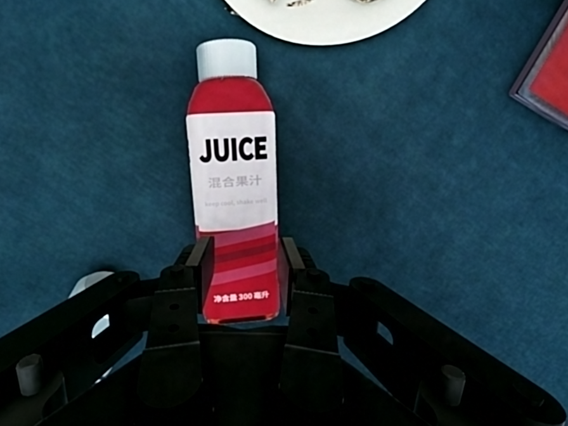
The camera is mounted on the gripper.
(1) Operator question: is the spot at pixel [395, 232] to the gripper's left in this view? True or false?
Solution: false
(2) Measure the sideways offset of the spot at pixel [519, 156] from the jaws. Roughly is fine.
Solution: Lining my fingers up with the spot at pixel [519, 156] takes a sideways move of 24 cm right.
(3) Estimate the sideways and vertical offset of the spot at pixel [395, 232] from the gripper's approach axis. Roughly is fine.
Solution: Aligning the claw with the spot at pixel [395, 232] in the end effector's frame takes 13 cm right and 3 cm down.
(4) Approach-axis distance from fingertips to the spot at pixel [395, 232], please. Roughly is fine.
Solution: Depth-wise, along the approach, the spot at pixel [395, 232] lies in front of the fingers by 12 cm.
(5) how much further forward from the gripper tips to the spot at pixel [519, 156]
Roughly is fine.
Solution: Counting only the direction the gripper points, the spot at pixel [519, 156] is ahead of the jaw tips by 13 cm.
